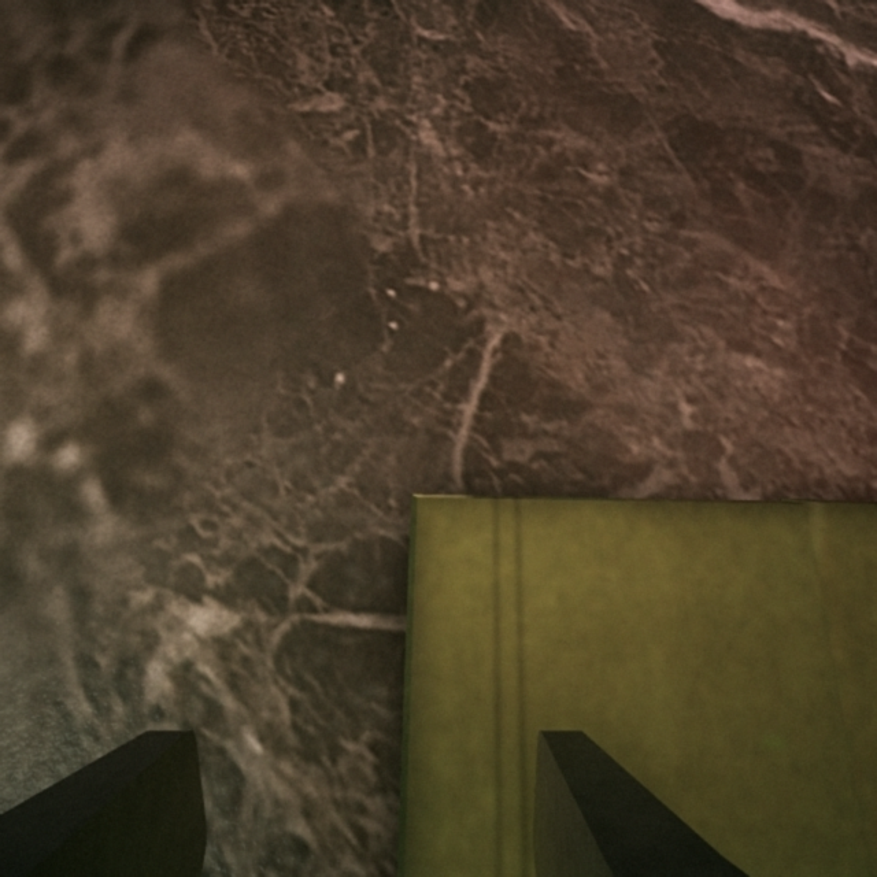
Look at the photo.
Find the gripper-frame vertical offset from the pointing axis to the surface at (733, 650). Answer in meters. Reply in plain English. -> The up/down offset of the surface at (733, 650) from the tool axis, in gripper coordinates, is 0.011 m down.
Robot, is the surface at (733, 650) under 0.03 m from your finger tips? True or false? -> False.
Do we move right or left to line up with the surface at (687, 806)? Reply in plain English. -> To reach the surface at (687, 806), the hand has to go right.
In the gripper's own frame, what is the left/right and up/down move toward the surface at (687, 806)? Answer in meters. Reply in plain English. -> To line the gripper up with the surface at (687, 806) in its own frame, it should move 0.045 m right and 0.028 m down.
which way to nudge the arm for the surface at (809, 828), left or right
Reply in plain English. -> The side of the gripper that the surface at (809, 828) is on is the right.
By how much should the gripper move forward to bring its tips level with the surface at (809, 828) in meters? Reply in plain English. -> Ignoring sideways offset, the surface at (809, 828) is ahead of the fingertips along the gripper's axis by 0.025 m.
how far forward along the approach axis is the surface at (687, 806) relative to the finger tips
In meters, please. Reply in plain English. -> In the pointing direction, the distance still to close between the jaws and the surface at (687, 806) is 0.027 m.
